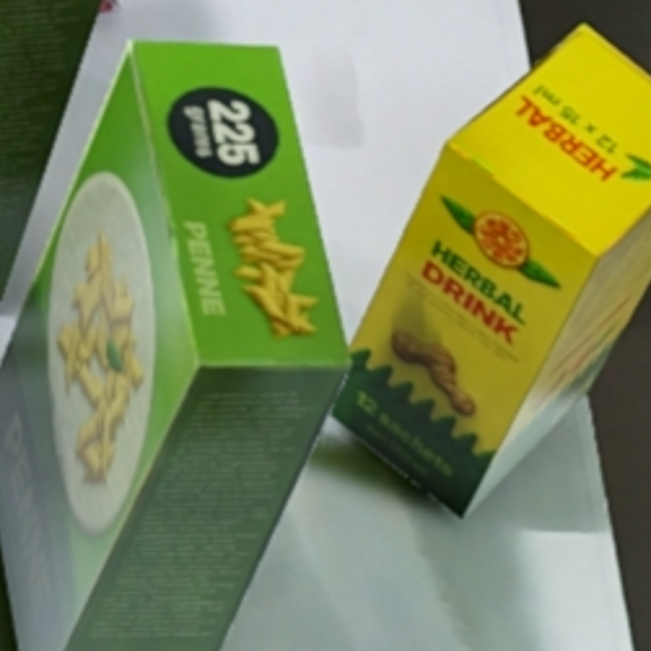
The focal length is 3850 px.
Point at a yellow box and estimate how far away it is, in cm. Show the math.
Pixel: (462, 398)
Opposite edges: (402, 472), (630, 62)
Size in pixels = √((630 − 402)² + (472 − 62)²) = 469 px
True size ≈ 12.6 cm
Depth = focal length × true size / size in pixels = 3850 × 12.6 / 469 = 103.4 cm
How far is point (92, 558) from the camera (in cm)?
89.7
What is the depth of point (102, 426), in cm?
89.6
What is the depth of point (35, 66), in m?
0.938
